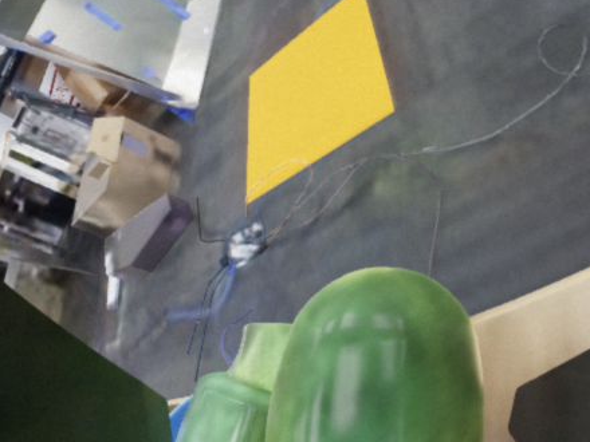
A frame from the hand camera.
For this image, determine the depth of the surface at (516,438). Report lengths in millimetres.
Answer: 90 millimetres
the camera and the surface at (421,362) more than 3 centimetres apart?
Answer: yes
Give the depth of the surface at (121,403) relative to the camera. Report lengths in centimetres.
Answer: 6.6 centimetres
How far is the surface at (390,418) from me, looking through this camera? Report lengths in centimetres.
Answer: 6.8 centimetres
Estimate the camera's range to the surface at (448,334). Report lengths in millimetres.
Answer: 73 millimetres
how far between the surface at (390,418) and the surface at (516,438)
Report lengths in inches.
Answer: 1.7 inches
